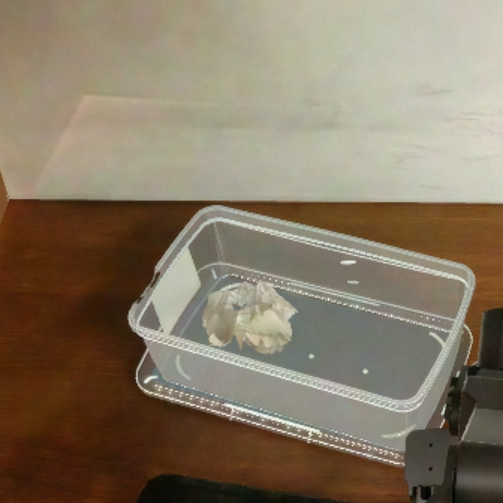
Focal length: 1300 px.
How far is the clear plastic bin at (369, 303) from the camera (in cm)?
135.4
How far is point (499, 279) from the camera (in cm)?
142.8
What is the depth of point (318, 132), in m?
1.460
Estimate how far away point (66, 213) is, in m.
1.552
